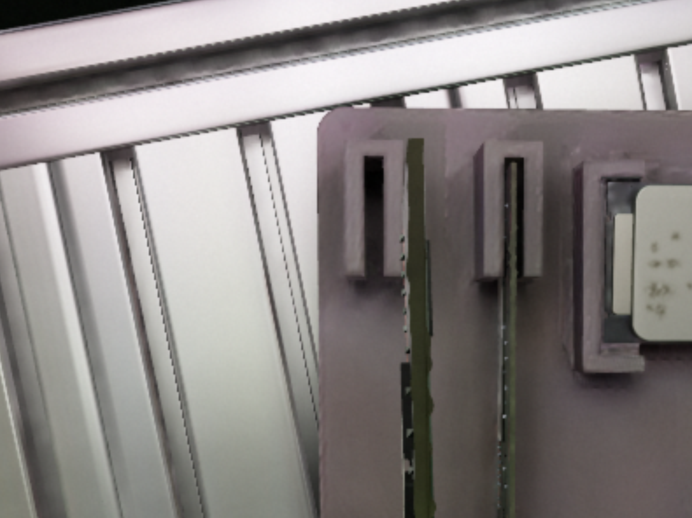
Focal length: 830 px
Q1. what is distance between pixel (522, 91) and the memory stick @ (508, 315)
(A) 44 millimeters
(B) 84 millimeters
A1. B

Q2. what is distance between pixel (251, 209) and pixel (186, 401)
(A) 86 millimeters
(B) 60 millimeters
A2. B

Q3. what is distance between pixel (360, 116) and pixel (296, 172)
(A) 25 millimeters
(B) 13 millimeters
A3. A

Q4. what is distance between pixel (134, 391) and pixel (30, 118)
(A) 84 millimeters
(B) 134 millimeters
A4. A

Q5. Okay, pixel (186, 401) versus the memory stick @ (508, 315): which one's closer to the camera?
(A) pixel (186, 401)
(B) the memory stick @ (508, 315)
A5. B

Q6. At what distance from the camera does pixel (30, 118) appear?
(A) 530 millimeters
(B) 1102 millimeters
(C) 255 millimeters
A6. C

